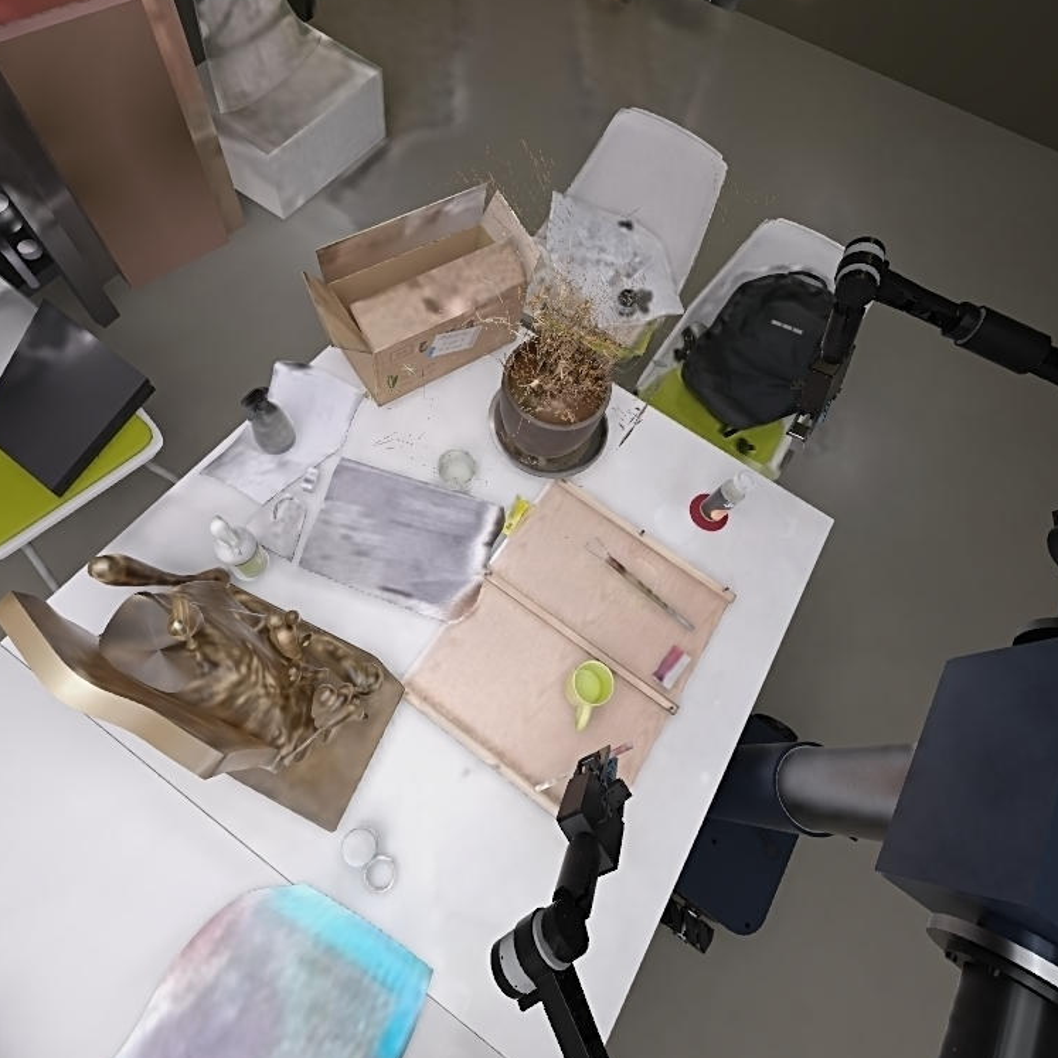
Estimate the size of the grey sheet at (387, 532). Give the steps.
Real span ≈ 36.2 cm
Edges: (320, 508), (485, 568)
Apparent span = √((485 - 320)² + (568 - 508)²) = 176 px
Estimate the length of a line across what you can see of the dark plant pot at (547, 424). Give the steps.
Real span ≈ 22.0 cm
Edges: (517, 347), (611, 396)
Apparent span = √((611 - 517)² + (396 - 347)²) = 106 px
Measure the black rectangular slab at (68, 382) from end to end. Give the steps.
Real span ≈ 33.7 cm
Edges: (11, 457), (101, 341)
Apparent span = √((101 - 11)² + (457 - 341)²) = 147 px
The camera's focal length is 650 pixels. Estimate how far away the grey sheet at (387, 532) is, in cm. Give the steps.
Depth = focal length × real span / apparent span = 650 × 36.2 / 176 = 133.7 cm
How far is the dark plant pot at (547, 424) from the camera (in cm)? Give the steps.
Depth = focal length × real span / apparent span = 650 × 22.0 / 106 = 134.9 cm
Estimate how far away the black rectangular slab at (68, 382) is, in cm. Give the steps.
Depth = focal length × real span / apparent span = 650 × 33.7 / 147 = 149.0 cm
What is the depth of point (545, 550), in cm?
139.1
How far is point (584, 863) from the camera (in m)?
0.799
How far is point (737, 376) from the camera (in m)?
1.857
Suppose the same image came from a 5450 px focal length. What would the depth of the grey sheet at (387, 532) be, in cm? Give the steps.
Depth = focal length × real span / apparent span = 5450 × 36.2 / 176 = 1121.0 cm
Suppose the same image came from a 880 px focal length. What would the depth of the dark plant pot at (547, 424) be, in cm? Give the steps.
Depth = focal length × real span / apparent span = 880 × 22.0 / 106 = 182.6 cm
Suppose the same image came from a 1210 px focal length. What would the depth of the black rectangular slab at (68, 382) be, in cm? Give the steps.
Depth = focal length × real span / apparent span = 1210 × 33.7 / 147 = 277.4 cm
